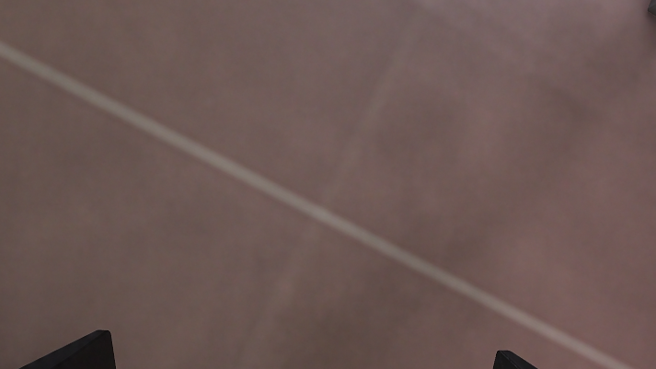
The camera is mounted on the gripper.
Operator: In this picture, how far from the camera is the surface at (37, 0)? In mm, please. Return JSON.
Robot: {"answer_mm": 253}
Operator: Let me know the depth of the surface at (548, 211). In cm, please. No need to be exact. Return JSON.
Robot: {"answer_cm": 30}
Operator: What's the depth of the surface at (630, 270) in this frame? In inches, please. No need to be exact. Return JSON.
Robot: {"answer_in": 12}
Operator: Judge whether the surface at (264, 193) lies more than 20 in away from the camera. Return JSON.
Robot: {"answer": false}
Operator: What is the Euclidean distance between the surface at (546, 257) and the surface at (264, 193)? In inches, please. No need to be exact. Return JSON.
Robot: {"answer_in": 7}
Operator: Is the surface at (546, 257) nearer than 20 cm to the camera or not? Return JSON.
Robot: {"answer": false}
